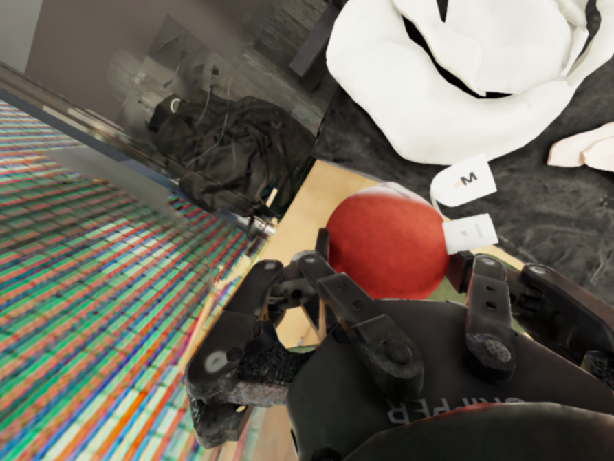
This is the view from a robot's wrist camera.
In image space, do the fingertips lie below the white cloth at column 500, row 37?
yes
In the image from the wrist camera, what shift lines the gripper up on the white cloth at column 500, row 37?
right 99 mm, up 144 mm
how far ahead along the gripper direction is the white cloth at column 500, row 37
71 mm
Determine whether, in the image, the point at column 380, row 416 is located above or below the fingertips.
below
